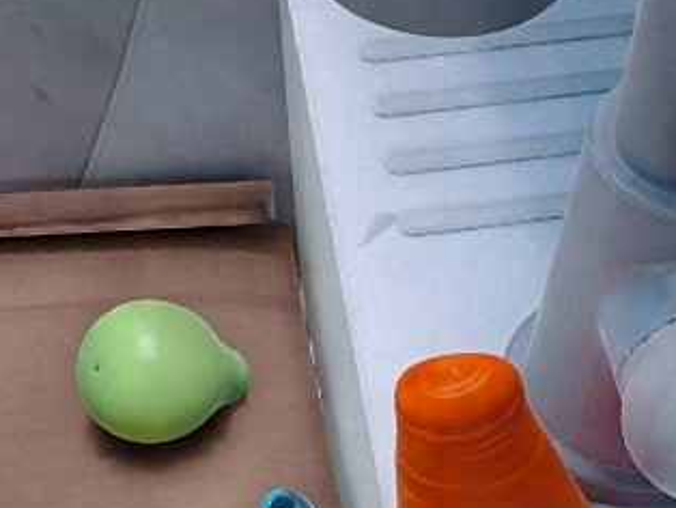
**Tell me the distance between point <526, 345> and the green pear at pixel <141, 362>. (in cm)**
13.4

**How much distance separates the camera from the green pear at pixel <141, 362> (cm)?**
43.4

**Estimate the camera's range to point <130, 74>. (in cm)**
46.6

**Checking: how far is point <526, 345> from my camera right now (cm)?**
33.1

